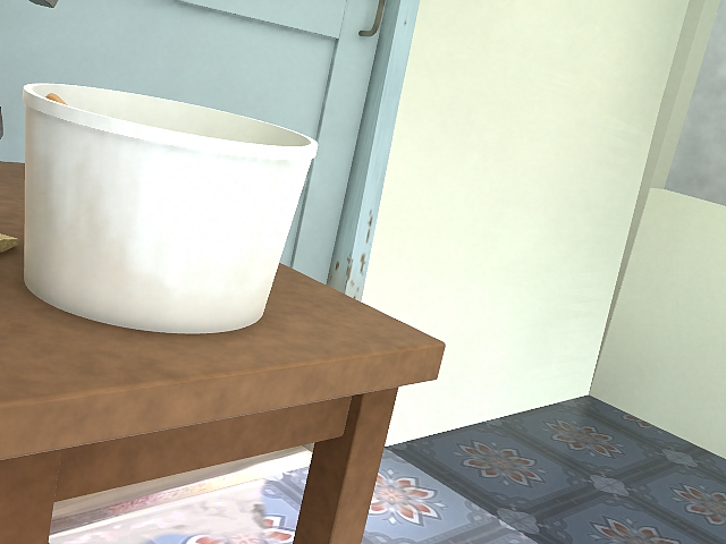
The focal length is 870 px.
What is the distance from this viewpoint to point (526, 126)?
2.192 metres

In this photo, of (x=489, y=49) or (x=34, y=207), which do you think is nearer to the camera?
(x=34, y=207)

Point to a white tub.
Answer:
(107, 219)

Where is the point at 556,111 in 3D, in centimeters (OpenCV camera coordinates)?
(50.4, -41.8, 226.9)

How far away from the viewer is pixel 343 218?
1.877m

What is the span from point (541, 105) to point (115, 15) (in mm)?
1187

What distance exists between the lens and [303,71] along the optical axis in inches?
66.54

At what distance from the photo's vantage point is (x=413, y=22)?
179.3 cm

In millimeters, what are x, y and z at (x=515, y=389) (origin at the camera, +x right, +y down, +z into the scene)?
(440, 338, 2511)

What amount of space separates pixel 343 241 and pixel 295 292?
3.831 ft

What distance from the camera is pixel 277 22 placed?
1596mm

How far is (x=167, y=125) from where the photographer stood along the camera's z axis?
69.6 centimetres

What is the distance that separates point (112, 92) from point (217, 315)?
215mm

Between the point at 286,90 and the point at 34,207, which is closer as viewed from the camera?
the point at 34,207

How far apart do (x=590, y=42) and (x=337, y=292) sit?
5.828ft

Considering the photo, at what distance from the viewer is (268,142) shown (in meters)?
0.682

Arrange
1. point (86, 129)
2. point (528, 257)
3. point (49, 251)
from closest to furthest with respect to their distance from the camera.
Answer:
point (86, 129), point (49, 251), point (528, 257)

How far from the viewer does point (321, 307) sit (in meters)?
0.690
